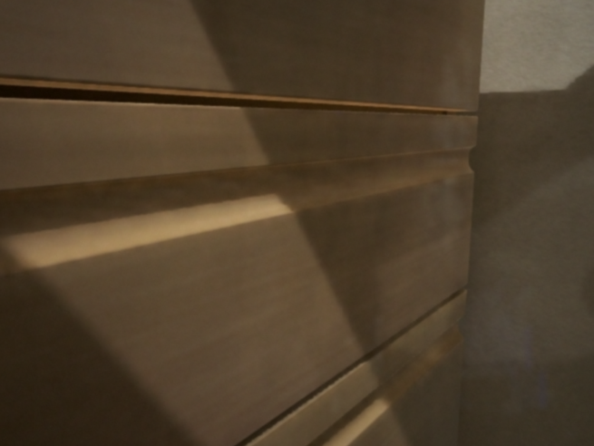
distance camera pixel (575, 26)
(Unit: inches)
roughly 16.7 in

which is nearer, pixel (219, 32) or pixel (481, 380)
pixel (219, 32)

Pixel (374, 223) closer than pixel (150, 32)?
no

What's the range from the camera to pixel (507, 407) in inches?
roughly 20.0 in

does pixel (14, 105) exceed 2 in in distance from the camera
yes

